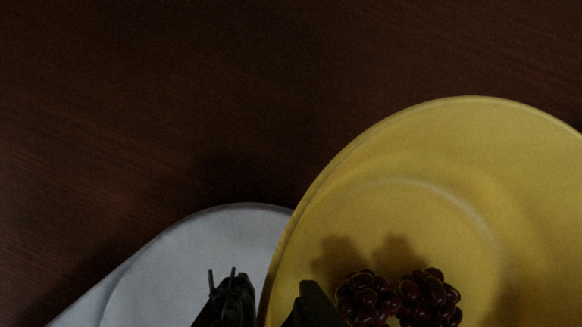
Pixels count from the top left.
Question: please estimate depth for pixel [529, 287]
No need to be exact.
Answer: 0.14 meters

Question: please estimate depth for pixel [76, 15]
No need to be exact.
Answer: 0.27 meters

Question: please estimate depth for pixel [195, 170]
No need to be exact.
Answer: 0.25 meters

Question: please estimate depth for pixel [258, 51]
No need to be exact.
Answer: 0.27 meters

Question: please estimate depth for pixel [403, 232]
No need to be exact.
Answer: 0.14 meters

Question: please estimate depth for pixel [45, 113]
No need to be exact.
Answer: 0.25 meters

